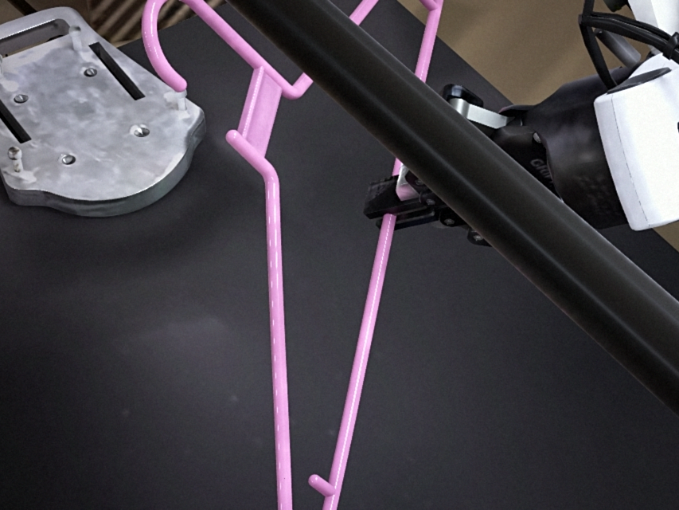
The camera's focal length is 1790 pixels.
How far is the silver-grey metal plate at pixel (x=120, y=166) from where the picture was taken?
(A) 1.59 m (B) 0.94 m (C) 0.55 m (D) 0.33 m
(A) 1.59 m
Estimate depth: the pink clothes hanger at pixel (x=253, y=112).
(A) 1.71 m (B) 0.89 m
(B) 0.89 m
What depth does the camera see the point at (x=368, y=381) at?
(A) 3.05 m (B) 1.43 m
(B) 1.43 m
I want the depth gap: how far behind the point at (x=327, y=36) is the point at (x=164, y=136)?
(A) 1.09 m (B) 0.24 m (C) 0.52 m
(A) 1.09 m
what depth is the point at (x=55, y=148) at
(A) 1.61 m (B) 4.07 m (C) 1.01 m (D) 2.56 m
(A) 1.61 m
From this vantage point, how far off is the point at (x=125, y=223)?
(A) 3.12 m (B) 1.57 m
(B) 1.57 m
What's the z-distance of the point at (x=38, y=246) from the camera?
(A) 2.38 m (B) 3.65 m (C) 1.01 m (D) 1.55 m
(D) 1.55 m
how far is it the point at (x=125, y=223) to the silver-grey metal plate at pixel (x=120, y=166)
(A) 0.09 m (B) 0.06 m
(B) 0.06 m
